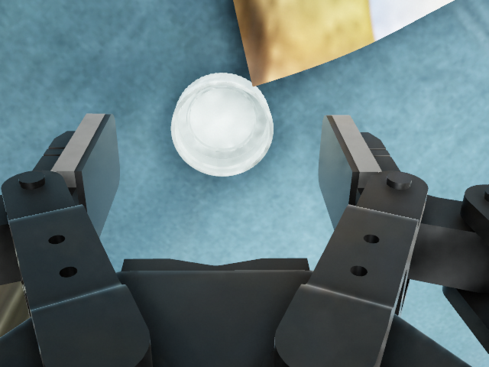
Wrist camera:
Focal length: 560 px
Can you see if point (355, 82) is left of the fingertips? No
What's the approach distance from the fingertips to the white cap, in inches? Around 1.4 inches
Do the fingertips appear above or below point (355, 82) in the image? Below
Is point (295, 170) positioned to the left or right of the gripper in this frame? Right
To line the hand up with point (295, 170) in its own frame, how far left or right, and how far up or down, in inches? 1.0 inches right / 1.0 inches down
